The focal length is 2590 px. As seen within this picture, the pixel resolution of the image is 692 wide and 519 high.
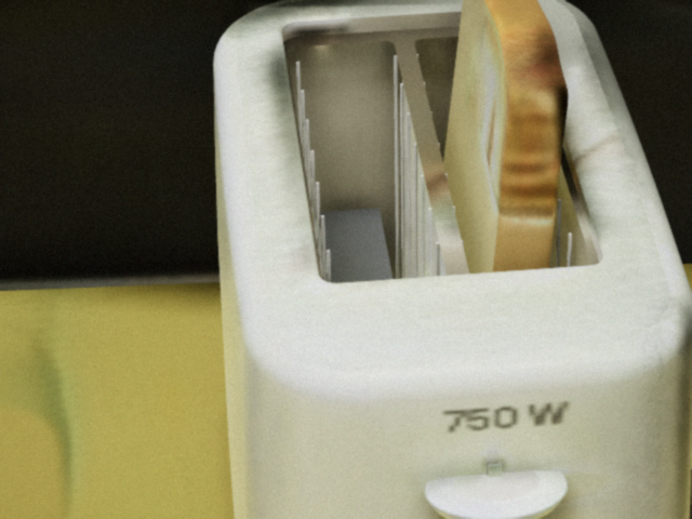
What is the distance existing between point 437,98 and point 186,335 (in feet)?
0.537

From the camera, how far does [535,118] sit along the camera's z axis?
29.45 inches

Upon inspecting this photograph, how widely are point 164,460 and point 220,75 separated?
0.161m

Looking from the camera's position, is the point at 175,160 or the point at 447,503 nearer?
the point at 447,503

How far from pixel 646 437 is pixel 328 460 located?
88 mm

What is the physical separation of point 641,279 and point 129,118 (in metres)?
0.298

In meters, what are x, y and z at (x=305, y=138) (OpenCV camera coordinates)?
(-0.013, -0.039, 0.838)

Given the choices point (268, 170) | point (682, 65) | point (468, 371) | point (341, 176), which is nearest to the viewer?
point (468, 371)

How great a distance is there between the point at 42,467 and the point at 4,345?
0.253 ft

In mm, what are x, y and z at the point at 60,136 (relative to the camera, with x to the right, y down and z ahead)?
(-107, -46, 972)

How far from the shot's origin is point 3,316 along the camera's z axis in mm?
994

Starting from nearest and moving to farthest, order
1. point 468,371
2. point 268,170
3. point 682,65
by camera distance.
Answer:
1. point 468,371
2. point 268,170
3. point 682,65

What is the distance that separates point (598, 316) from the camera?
70.8 cm

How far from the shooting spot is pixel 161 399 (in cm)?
94.8

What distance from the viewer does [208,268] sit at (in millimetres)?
1010

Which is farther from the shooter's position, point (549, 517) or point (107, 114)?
point (107, 114)

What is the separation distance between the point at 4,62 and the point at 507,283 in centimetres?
27.5

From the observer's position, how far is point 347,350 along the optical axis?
0.697m

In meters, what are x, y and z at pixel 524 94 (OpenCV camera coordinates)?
(0.051, -0.047, 0.744)

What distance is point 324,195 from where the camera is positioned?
0.891m

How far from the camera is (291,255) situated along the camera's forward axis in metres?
0.736

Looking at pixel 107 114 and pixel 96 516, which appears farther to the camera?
pixel 107 114

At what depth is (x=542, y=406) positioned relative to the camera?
0.697 metres
